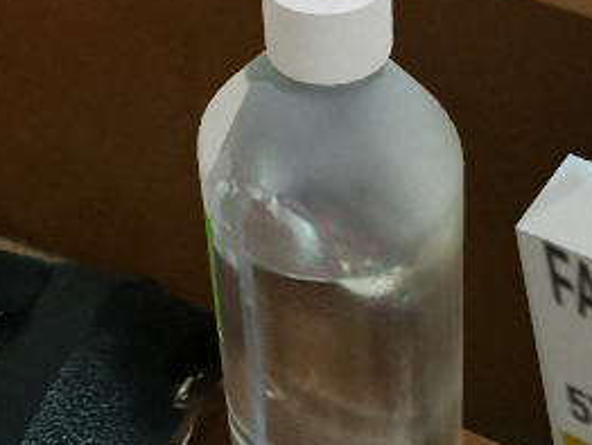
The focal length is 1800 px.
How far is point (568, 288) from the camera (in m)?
0.365
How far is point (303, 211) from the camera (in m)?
0.367
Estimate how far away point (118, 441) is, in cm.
44.9
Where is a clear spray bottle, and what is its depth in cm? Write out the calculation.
Pixel: (351, 181)
Edge pixels: (217, 318), (463, 318)
Apparent size = 463 - 217 = 246 px
Physical size: about 5.5 cm
Depth = focal length * physical size / apparent size = 1800 * 5.5 / 246 = 40.2 cm
